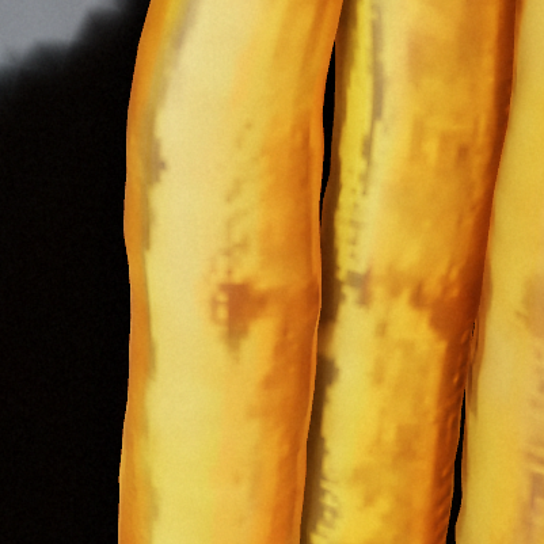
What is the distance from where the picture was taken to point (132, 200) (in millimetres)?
195

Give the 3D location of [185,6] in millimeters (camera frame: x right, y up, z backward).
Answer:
(-14, 43, -179)

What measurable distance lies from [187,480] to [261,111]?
70 mm

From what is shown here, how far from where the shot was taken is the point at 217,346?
0.195 metres

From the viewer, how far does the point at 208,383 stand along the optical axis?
7.79 inches

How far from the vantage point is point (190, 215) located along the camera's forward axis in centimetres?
18.8

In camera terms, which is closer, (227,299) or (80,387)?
(227,299)

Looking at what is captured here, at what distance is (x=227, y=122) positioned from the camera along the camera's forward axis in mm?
182

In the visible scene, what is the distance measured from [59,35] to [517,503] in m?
0.115

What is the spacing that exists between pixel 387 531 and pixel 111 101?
3.78 inches

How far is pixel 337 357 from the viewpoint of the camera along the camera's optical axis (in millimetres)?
206

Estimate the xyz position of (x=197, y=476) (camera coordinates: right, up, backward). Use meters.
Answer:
(-0.014, -0.037, -0.205)

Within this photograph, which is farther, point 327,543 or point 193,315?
point 327,543

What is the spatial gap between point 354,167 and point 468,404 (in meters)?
0.054

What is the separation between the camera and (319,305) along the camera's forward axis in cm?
20.3

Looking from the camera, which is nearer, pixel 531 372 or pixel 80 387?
pixel 531 372

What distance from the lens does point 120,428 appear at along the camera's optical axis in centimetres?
22.3
